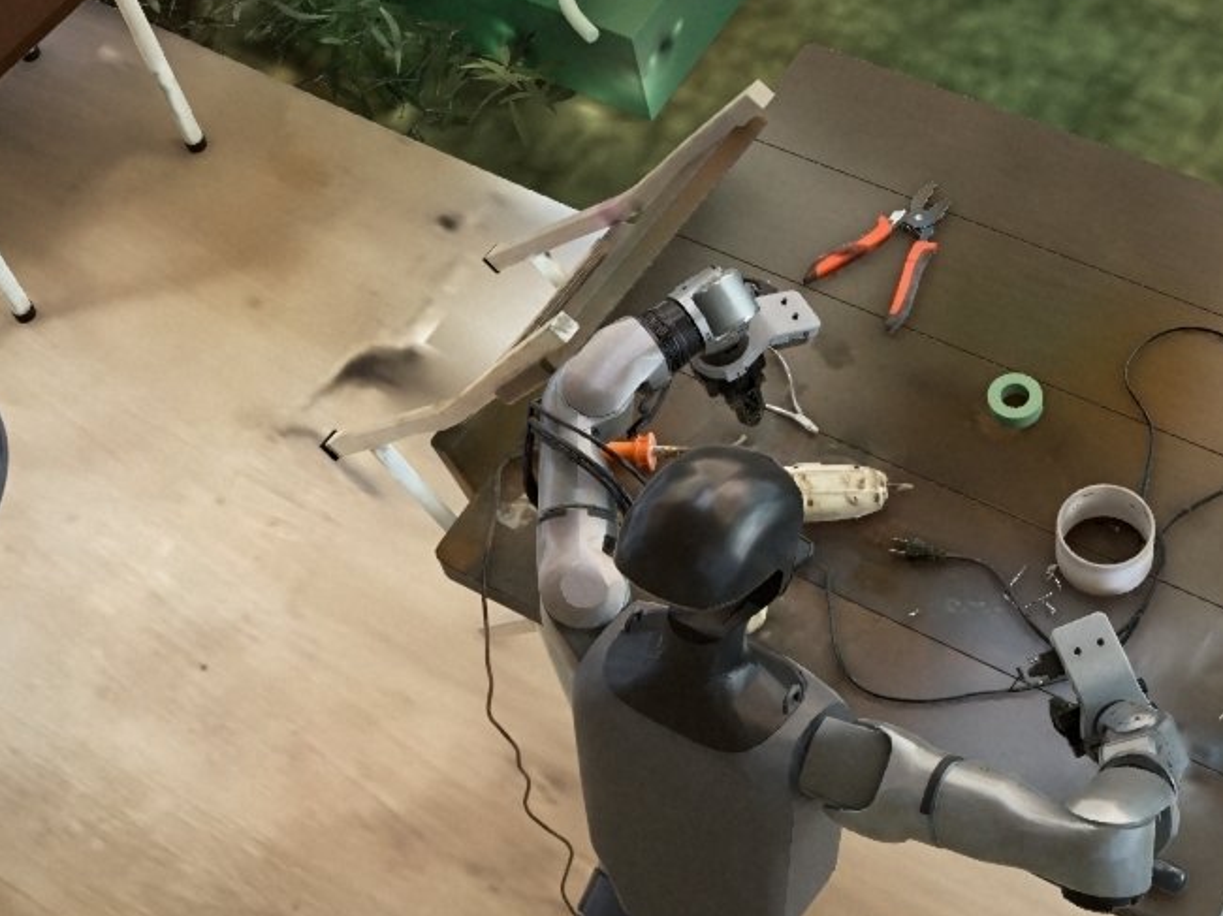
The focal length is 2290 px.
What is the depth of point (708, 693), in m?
1.690
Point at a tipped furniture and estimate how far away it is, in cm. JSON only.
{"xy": [471, 437], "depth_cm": 255.4}
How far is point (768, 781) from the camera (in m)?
1.682
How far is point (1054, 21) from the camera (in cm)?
369.3
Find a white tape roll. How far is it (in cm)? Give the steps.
Pixel: (1071, 514)
Edges: (1105, 485), (1105, 596)
Size in the image = 596 - 485 = 111 px
Actual size ≈ 10.0 cm
Depth = focal length × actual size / size in the image = 2290 × 10.0 / 111 = 206.3 cm
